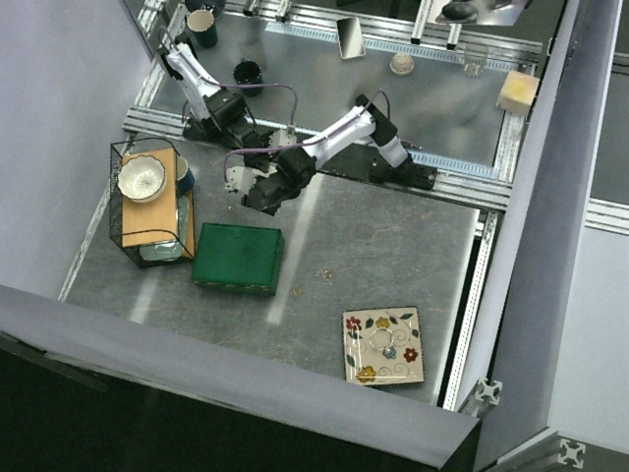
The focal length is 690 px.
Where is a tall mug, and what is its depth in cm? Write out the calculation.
Position in the image: (201, 28)
Endpoints: (192, 34), (215, 24)
Size in the image = sqrt((215 - 192)**2 + (34 - 24)**2) = 25 px
Actual size ~ 8.0 cm
Depth = focal length * actual size / size in the image = 690 * 8.0 / 25 = 220.8 cm
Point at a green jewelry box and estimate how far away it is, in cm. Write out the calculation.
Position in the image: (243, 250)
Endpoints: (195, 253), (281, 263)
Size in the image = sqrt((281 - 195)**2 + (263 - 253)**2) = 87 px
Actual size ~ 24.3 cm
Depth = focal length * actual size / size in the image = 690 * 24.3 / 87 = 192.7 cm
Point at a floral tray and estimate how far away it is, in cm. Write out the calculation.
Position in the image: (363, 368)
Endpoints: (343, 349), (422, 344)
Size in the image = sqrt((422 - 343)**2 + (349 - 344)**2) = 79 px
Actual size ~ 21.3 cm
Depth = focal length * actual size / size in the image = 690 * 21.3 / 79 = 186.0 cm
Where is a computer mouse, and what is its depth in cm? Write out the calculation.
Position in the image: (451, 10)
Endpoints: (441, 12), (478, 12)
Size in the image = 478 - 441 = 37 px
Actual size ~ 10.1 cm
Depth = focal length * actual size / size in the image = 690 * 10.1 / 37 = 188.4 cm
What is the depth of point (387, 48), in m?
2.242
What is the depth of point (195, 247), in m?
2.048
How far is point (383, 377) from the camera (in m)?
1.831
